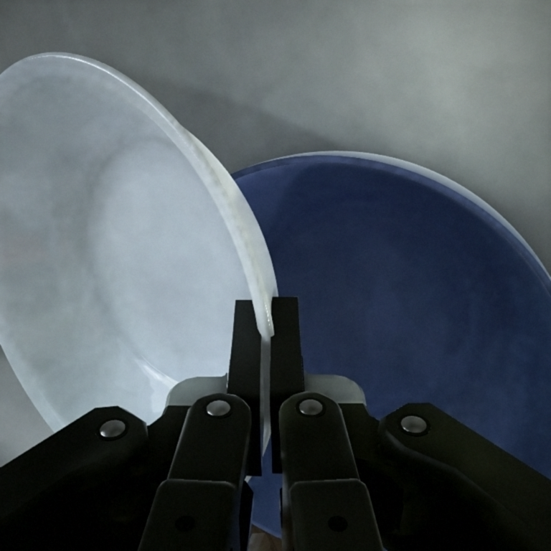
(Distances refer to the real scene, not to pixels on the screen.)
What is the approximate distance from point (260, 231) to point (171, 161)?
4.5cm

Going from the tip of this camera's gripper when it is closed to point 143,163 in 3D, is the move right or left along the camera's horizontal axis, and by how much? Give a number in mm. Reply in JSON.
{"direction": "left", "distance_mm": 39}

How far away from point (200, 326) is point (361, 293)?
0.104m

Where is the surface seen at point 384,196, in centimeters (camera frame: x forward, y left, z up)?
(26.4, -4.5, 3.3)

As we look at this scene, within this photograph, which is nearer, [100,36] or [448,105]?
[448,105]

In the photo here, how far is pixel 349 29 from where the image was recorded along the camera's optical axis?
0.821ft

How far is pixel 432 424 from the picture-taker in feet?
0.367

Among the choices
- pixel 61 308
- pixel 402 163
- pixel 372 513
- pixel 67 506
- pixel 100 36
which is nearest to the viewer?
pixel 372 513

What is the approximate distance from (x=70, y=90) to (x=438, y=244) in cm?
16.0

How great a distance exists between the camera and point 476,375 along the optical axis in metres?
0.281

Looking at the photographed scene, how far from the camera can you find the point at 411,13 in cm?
24.1

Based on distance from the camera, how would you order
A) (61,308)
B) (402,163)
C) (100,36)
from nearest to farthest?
1. (402,163)
2. (61,308)
3. (100,36)

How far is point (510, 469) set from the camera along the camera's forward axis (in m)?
0.102

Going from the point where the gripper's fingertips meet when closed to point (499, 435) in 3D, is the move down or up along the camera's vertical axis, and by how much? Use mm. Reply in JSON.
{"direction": "down", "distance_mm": 51}

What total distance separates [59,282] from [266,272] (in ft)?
0.358

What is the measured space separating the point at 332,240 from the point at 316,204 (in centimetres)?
1.9

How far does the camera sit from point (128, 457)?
0.108m

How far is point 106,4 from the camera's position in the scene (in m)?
0.280

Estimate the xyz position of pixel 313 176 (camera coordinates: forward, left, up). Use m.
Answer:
(0.259, -0.015, 0.040)

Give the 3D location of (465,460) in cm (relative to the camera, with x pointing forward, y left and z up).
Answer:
(10.4, -3.1, -3.0)

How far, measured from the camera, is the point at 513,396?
264mm

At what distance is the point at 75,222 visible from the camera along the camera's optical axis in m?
0.226

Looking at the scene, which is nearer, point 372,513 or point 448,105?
point 372,513

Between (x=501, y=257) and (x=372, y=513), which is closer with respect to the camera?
(x=372, y=513)

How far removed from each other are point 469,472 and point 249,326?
0.201 ft

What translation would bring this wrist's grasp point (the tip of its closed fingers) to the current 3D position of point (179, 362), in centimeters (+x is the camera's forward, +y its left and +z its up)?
(5.6, 3.1, -1.4)

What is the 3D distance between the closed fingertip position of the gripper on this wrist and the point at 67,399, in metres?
0.101
